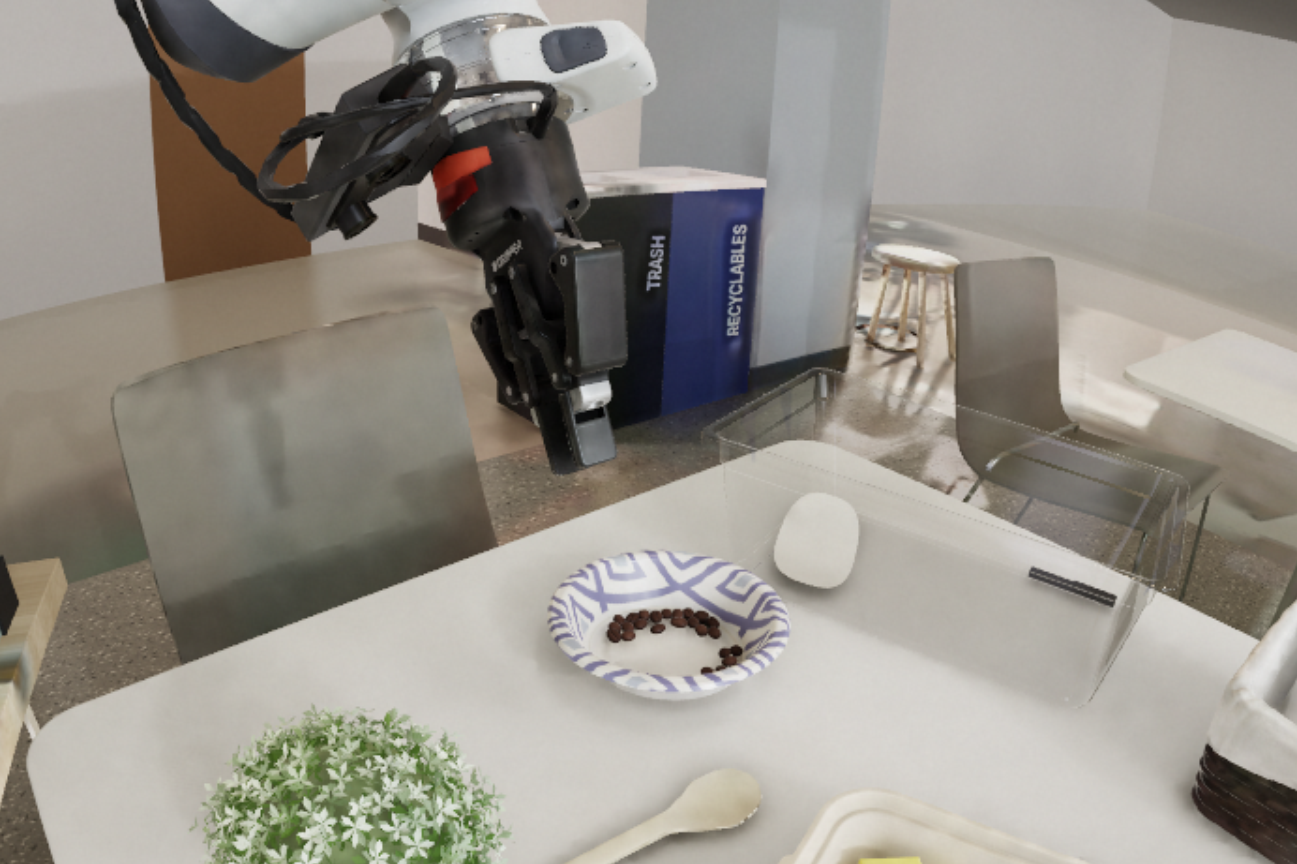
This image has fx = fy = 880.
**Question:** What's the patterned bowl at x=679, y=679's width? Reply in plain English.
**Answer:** Around 0.147 m across.

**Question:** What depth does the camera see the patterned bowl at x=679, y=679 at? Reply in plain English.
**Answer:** Somewhere near 0.483 m.

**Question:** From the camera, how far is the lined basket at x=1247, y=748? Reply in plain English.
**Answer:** It's about 0.391 m away.

